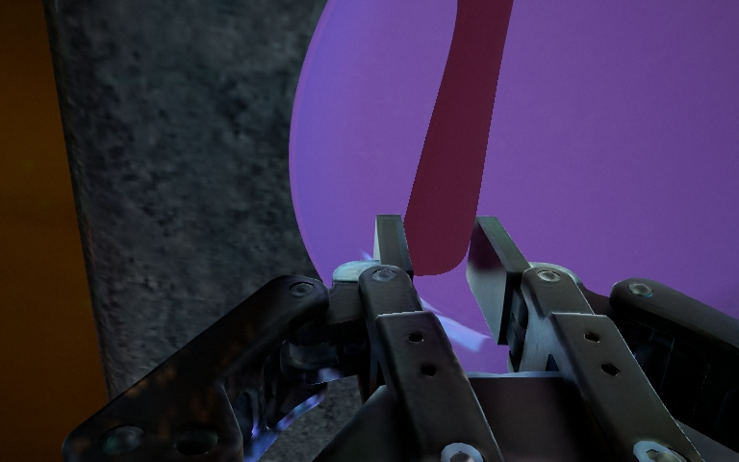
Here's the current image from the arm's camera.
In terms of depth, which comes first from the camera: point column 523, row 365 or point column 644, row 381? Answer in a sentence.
Comparing how far point column 523, row 365 and point column 644, row 381 are from the camera, the nearer is point column 644, row 381.

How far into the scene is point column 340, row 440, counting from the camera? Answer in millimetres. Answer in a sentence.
The photo places point column 340, row 440 at a depth of 84 millimeters.

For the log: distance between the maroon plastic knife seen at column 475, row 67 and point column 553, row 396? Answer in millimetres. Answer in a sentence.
Going straight from the maroon plastic knife seen at column 475, row 67 to point column 553, row 396 covers 69 millimeters.

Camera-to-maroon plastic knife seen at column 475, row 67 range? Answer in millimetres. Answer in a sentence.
Measured from the camera, the maroon plastic knife seen at column 475, row 67 is 121 millimeters away.

